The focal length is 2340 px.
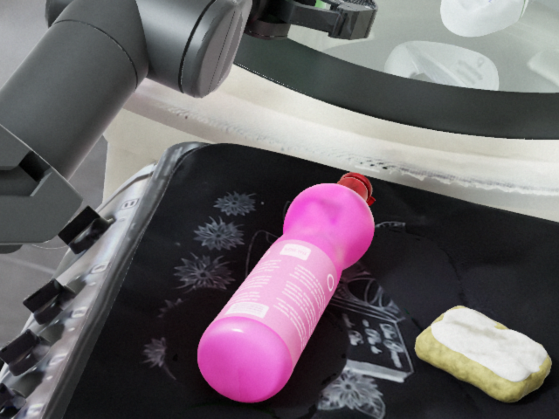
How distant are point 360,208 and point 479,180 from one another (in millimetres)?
312

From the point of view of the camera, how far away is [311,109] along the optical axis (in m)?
2.139

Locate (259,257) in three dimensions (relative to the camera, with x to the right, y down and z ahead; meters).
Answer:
(-0.016, 0.038, 1.857)

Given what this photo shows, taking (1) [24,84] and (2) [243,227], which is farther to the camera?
(2) [243,227]

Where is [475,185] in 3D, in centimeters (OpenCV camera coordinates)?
(17.7, -2.2, 211.3)

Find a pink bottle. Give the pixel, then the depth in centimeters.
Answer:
(319, 225), 179.8 centimeters

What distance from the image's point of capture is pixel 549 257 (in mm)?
1912

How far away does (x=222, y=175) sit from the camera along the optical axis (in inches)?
76.60

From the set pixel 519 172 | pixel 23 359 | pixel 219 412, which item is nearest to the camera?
pixel 219 412

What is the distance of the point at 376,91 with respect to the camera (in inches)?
85.11

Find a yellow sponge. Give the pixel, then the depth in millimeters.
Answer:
[457, 340], 1762 millimeters

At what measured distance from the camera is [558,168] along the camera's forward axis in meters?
2.117

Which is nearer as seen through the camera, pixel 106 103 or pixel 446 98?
pixel 106 103

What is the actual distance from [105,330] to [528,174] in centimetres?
52.0

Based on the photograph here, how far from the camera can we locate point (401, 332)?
1802mm

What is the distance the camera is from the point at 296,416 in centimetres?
170.2

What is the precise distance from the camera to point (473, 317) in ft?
5.865

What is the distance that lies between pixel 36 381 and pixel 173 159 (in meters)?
0.270

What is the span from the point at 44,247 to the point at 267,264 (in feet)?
3.444
